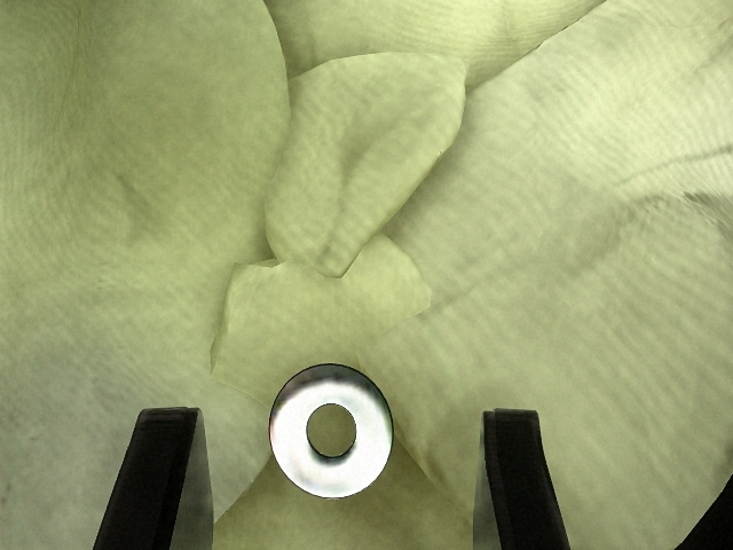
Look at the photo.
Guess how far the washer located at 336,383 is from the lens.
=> I'd say 14.0 cm.
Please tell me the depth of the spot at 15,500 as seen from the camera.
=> About 14.0 cm.
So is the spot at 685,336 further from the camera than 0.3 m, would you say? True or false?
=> false
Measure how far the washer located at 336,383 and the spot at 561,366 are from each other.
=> About 3.8 cm apart.
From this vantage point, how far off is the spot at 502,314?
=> Around 15.0 cm.
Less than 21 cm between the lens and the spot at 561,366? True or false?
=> true
